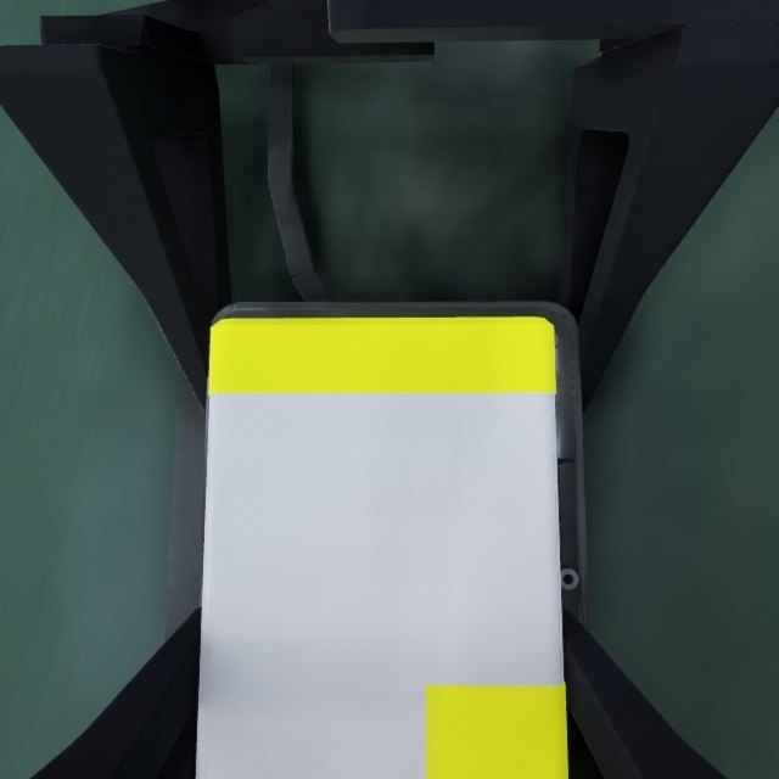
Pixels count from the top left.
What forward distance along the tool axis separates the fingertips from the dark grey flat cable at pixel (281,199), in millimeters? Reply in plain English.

Depth-wise, along the approach, the dark grey flat cable at pixel (281,199) lies in front of the fingers by 80 millimeters.

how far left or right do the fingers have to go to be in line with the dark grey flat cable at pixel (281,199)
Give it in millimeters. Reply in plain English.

Measured left/right from the fingertips, the dark grey flat cable at pixel (281,199) sits 24 millimeters left.

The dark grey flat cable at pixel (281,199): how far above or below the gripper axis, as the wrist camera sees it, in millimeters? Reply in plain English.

In the gripper frame, the vertical correction needed to align with the dark grey flat cable at pixel (281,199) is 52 millimeters up.

